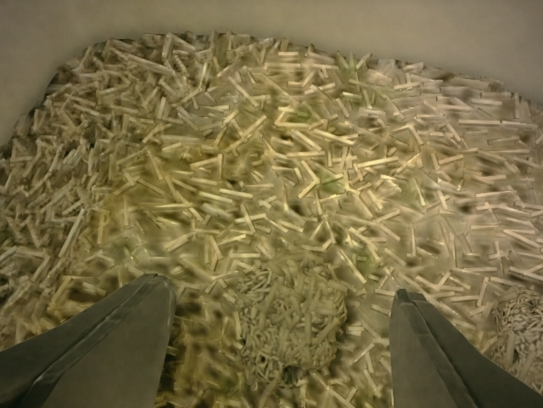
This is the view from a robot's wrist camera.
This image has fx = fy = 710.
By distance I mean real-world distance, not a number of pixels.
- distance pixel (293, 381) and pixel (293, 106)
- About 6.5 centimetres
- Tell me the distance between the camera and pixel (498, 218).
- About 17.1 centimetres
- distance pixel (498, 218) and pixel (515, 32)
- About 4.3 centimetres
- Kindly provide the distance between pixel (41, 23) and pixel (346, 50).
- About 7.3 centimetres
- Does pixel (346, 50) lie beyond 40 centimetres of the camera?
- No
